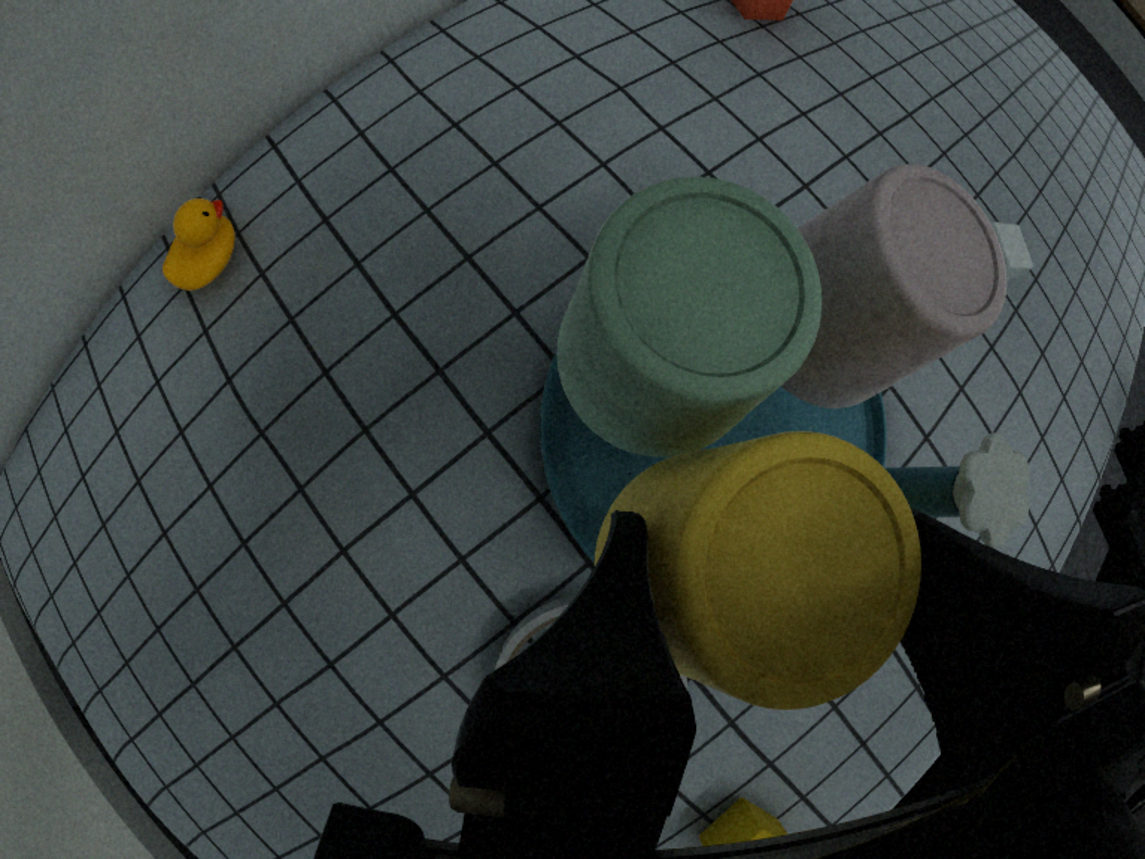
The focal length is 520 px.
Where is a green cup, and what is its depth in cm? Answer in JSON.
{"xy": [692, 255], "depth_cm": 10.9}
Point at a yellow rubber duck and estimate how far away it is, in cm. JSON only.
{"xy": [213, 243], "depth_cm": 23.0}
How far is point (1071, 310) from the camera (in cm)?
26.8
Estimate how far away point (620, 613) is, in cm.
6.9
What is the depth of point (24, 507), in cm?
22.6
